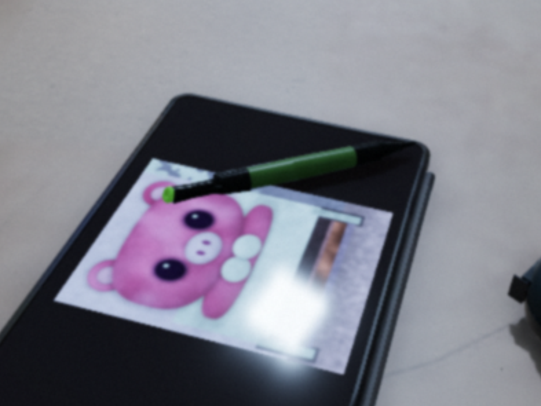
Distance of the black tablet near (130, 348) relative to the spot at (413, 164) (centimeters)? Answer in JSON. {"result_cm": 20.1}
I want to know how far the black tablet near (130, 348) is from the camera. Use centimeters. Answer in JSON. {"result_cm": 38.5}
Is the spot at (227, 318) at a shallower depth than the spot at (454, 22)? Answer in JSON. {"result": true}
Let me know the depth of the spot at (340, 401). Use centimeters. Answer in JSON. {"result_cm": 36.5}
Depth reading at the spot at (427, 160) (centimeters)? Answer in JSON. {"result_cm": 49.1}
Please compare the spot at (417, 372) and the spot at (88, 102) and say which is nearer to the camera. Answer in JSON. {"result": "spot at (417, 372)"}
